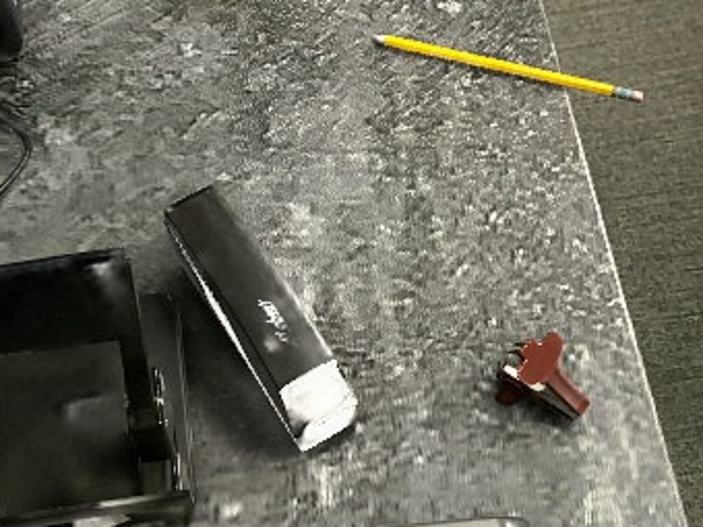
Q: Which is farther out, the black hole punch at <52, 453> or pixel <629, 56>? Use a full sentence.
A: Of the black hole punch at <52, 453> and pixel <629, 56>, the camera is farther from pixel <629, 56>.
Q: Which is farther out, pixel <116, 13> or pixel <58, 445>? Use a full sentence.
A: Of pixel <116, 13> and pixel <58, 445>, the camera is farther from pixel <116, 13>.
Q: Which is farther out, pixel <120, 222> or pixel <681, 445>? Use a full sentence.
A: Of pixel <120, 222> and pixel <681, 445>, the camera is farther from pixel <681, 445>.
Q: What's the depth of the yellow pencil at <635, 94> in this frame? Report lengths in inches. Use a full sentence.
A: The z-distance from the camera to the yellow pencil at <635, 94> is 45.9 inches.
